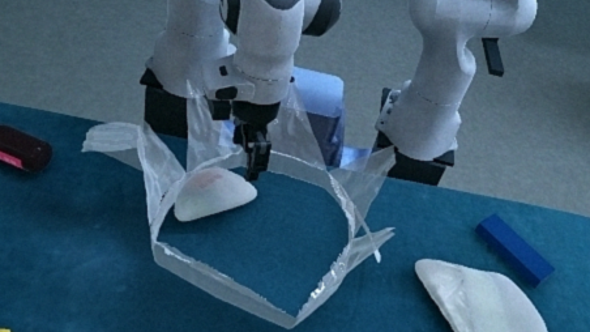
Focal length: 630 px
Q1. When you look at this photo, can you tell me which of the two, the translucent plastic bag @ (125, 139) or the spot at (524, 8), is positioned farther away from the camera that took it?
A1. spot at (524, 8)

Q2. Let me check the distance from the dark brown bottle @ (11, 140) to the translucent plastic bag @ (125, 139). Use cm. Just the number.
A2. 23.9

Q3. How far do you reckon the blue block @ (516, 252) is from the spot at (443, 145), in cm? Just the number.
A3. 28.3

